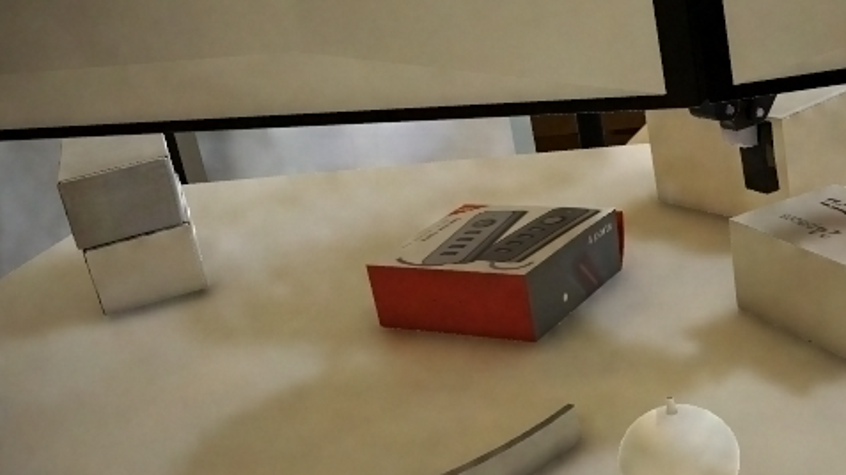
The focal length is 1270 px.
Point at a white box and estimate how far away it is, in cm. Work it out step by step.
Location: (130, 192)
Opposite edges: (60, 197), (173, 167)
Size in pixels = √((173 - 60)² + (197 - 167)²) = 117 px
Real size ≈ 7.8 cm
Distance from the camera = focal length · real size / size in pixels = 1270 · 7.8 / 117 = 84.7 cm
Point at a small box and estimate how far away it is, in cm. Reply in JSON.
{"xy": [836, 236], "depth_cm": 68.0}
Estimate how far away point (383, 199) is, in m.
1.08
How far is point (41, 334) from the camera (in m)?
0.90
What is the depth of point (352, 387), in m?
0.73
